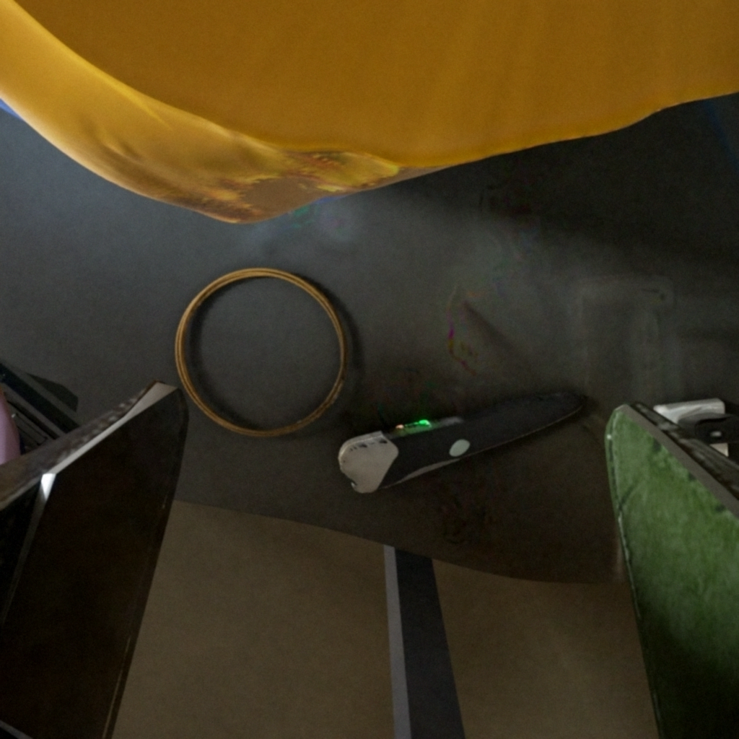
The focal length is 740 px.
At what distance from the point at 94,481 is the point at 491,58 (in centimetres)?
14.3

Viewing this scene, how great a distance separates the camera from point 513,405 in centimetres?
53.2

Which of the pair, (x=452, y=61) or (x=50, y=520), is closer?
(x=50, y=520)

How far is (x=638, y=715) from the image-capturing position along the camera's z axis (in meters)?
1.166

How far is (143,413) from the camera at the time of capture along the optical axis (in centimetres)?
12.7

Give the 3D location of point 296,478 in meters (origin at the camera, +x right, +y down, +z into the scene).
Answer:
(-0.057, 0.084, 0.570)

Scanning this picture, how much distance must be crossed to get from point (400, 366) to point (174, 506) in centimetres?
64.8

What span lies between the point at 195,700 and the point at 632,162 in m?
1.026

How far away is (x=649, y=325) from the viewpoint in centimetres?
53.2

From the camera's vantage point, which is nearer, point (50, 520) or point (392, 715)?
point (50, 520)

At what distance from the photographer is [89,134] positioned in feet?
0.593

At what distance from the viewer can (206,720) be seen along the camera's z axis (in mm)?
1159

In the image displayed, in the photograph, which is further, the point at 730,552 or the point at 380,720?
the point at 380,720

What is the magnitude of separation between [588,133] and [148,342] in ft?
1.307

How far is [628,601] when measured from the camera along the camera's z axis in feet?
3.673

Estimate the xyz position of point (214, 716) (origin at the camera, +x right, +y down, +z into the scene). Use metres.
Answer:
(-0.243, 0.545, 1.158)

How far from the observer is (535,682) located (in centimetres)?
115.0

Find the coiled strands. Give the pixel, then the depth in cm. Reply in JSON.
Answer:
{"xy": [208, 290], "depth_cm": 52.0}
